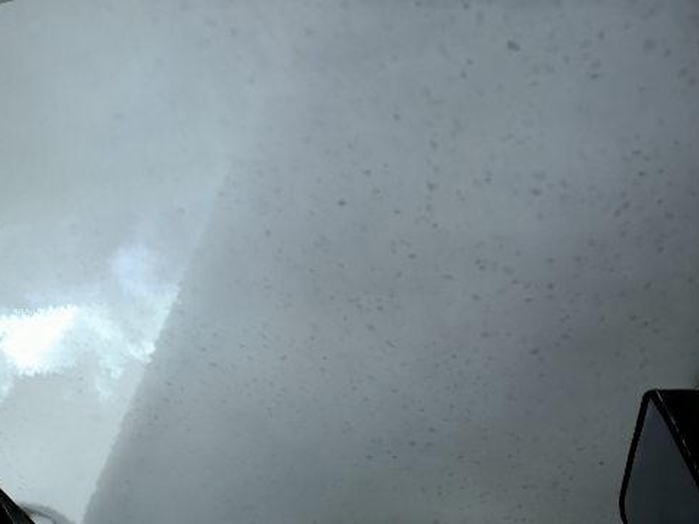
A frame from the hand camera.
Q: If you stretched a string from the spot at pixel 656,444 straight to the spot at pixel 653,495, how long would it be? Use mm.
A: 6 mm
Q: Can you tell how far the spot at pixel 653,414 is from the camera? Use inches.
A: 3.6 in
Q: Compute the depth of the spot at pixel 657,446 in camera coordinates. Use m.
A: 0.089 m
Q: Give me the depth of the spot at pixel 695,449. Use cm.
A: 8.1 cm
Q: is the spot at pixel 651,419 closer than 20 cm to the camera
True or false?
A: True
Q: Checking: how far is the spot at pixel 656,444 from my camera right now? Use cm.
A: 8.9 cm
